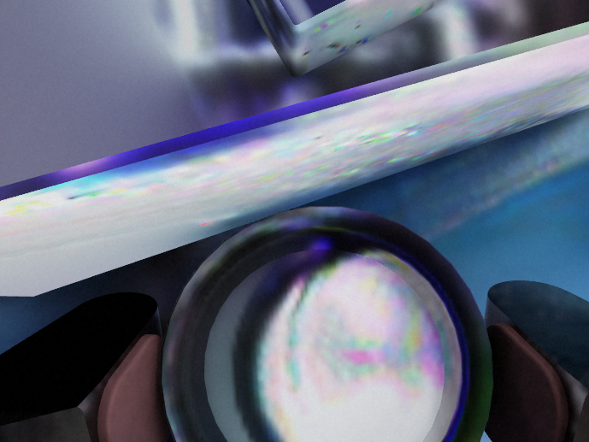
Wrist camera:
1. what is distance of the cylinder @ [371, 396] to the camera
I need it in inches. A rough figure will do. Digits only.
5
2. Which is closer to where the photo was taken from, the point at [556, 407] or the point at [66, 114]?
point at [556, 407]
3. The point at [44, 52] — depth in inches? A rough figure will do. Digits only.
8
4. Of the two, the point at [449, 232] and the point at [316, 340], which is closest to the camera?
point at [316, 340]
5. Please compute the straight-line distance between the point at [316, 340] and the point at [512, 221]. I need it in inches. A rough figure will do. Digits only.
4
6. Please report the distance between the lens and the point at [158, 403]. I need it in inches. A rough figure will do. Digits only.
5
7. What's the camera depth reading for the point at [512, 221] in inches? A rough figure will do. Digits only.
7
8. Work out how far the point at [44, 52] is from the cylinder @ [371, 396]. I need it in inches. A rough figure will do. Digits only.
7
